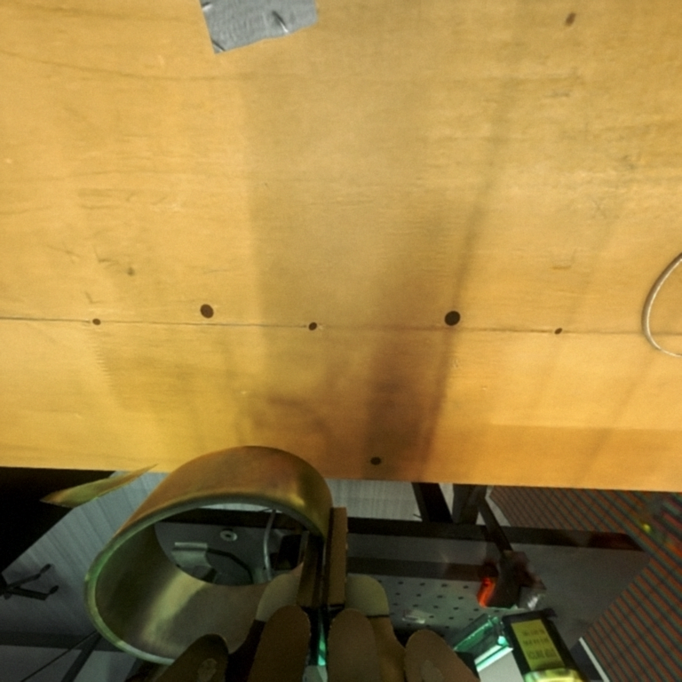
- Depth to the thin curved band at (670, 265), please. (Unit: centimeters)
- Around 12 centimeters.
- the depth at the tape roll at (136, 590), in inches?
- About 3 inches.
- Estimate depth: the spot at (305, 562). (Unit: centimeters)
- 8 centimeters from the camera.
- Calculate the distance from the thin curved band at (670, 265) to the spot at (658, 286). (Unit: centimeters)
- About 1 centimeter apart.
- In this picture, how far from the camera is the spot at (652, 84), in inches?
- Roughly 4 inches from the viewpoint.
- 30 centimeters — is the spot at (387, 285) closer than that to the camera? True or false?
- True
